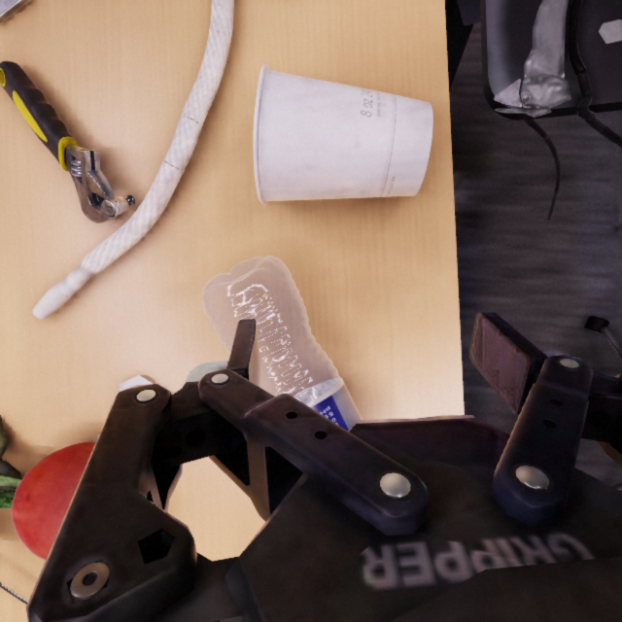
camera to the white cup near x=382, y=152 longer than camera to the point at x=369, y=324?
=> no
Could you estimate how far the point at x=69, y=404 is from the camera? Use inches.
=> Roughly 14.0 in from the viewpoint.
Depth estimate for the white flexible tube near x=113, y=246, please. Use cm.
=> The depth is 32.8 cm.
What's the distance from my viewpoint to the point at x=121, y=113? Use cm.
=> 34.2 cm, roughly.
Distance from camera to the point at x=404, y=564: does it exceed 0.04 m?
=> yes
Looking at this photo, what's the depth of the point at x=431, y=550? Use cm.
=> Around 6.7 cm.
